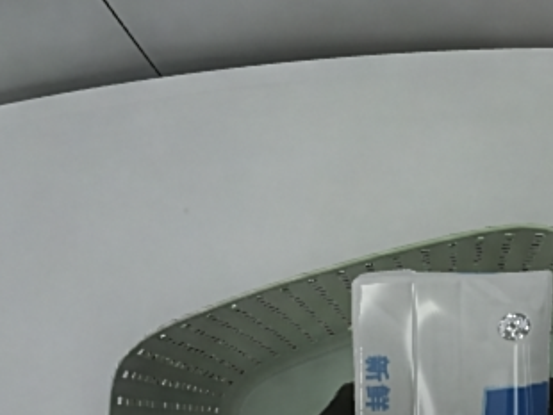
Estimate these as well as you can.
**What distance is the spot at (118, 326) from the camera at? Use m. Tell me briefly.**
Roughly 0.346 m.

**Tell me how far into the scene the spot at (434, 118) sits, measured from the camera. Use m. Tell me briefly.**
Estimated at 0.333 m.

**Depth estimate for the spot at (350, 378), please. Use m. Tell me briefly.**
About 0.294 m.

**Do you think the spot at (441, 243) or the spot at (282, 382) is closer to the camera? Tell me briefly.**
the spot at (441, 243)

